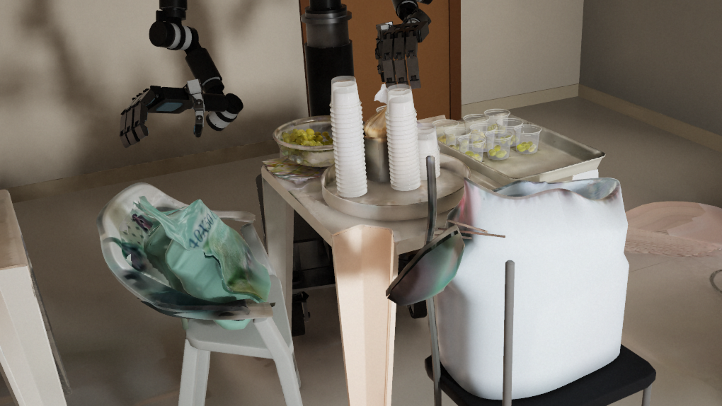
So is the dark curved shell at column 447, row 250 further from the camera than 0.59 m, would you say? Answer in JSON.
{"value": true}
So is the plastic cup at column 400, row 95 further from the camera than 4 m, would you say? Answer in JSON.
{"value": false}
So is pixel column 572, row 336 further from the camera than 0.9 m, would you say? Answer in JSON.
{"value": true}
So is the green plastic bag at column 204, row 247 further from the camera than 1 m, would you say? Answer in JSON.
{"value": true}
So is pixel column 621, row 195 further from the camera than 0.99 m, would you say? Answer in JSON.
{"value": true}
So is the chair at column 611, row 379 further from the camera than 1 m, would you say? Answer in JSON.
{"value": true}
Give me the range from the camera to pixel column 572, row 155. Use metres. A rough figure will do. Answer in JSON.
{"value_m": 2.1}
